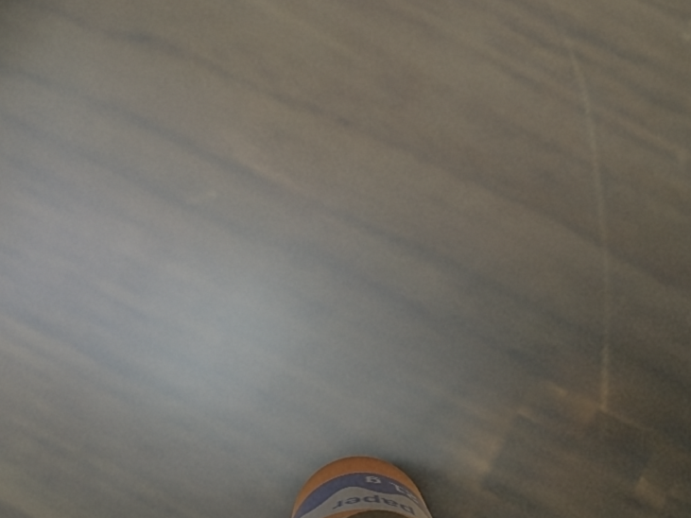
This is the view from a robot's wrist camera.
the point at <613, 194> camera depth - 0.16 meters.
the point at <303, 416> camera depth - 0.15 meters.
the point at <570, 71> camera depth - 0.16 meters.
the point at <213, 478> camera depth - 0.15 meters.
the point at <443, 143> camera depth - 0.16 meters.
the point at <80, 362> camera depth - 0.15 meters.
